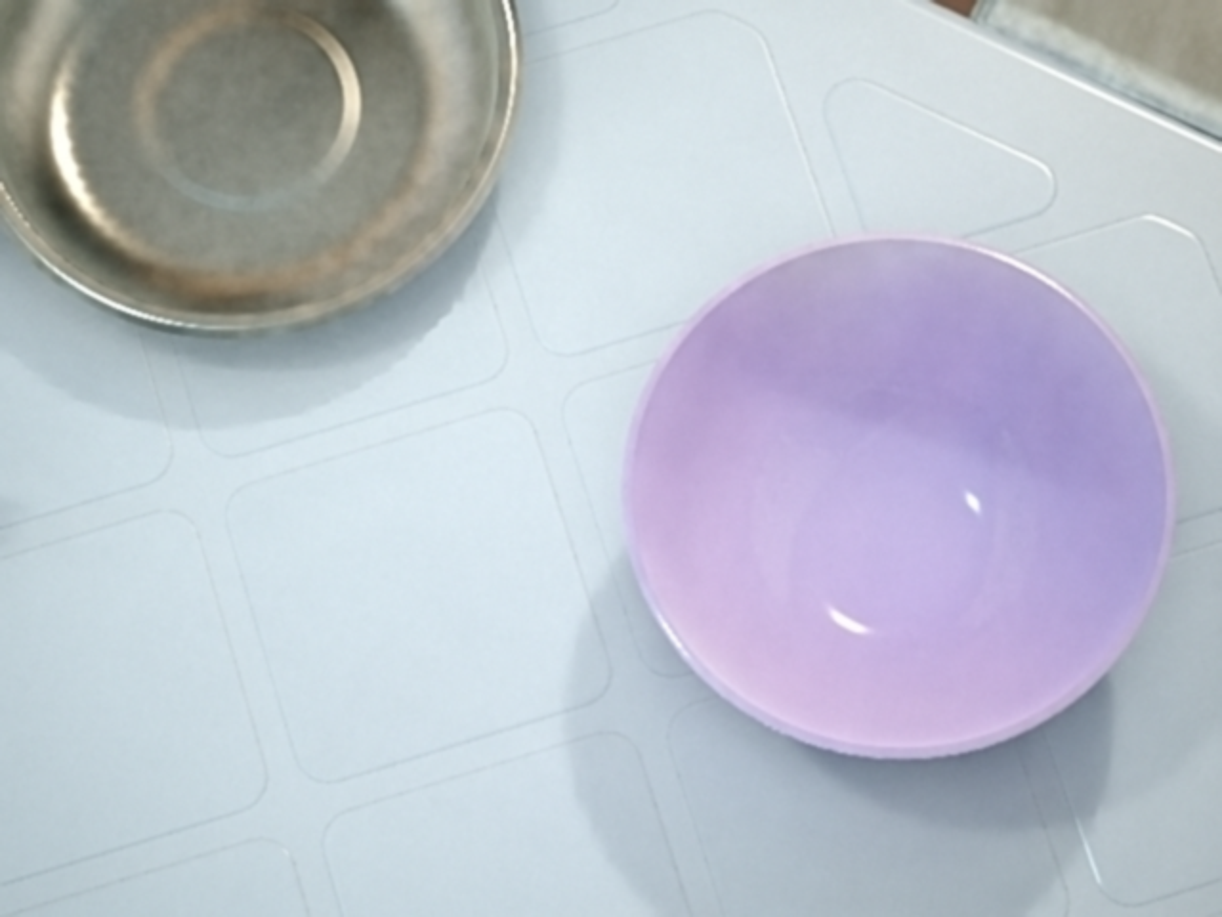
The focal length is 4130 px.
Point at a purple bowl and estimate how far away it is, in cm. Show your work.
Pixel: (898, 495)
Opposite edges: (621, 494), (1175, 494)
Apparent size = 1175 - 621 = 554 px
Real size ≈ 15.2 cm
Depth = focal length × real size / apparent size = 4130 × 15.2 / 554 = 113.3 cm
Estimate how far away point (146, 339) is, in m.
1.23
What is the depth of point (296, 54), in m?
1.25
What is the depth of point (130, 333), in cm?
122.7
